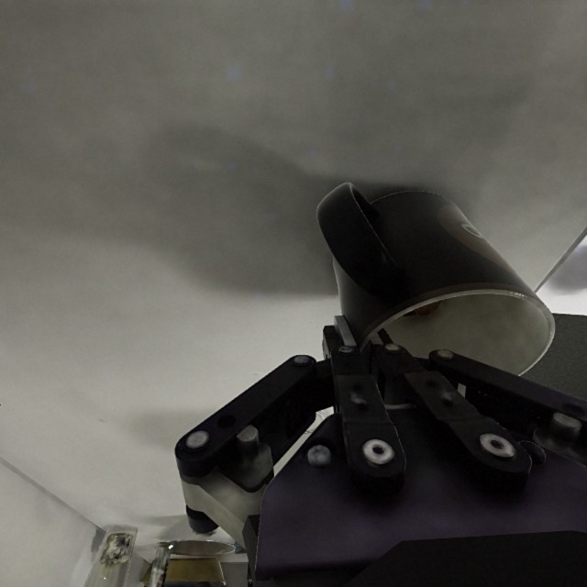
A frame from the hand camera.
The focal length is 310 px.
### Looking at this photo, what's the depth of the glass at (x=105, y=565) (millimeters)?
635 millimeters.

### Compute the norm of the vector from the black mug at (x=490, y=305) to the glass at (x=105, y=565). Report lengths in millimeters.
880 millimeters.

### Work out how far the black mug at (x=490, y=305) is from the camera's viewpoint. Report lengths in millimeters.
175 millimeters.

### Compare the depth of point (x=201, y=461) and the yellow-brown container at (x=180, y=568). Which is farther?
The yellow-brown container at (x=180, y=568).

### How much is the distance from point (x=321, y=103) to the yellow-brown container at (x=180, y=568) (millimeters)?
1338 millimeters.

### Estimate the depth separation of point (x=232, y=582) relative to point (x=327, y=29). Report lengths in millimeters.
915 millimeters.

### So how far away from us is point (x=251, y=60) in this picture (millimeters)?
140 millimeters.

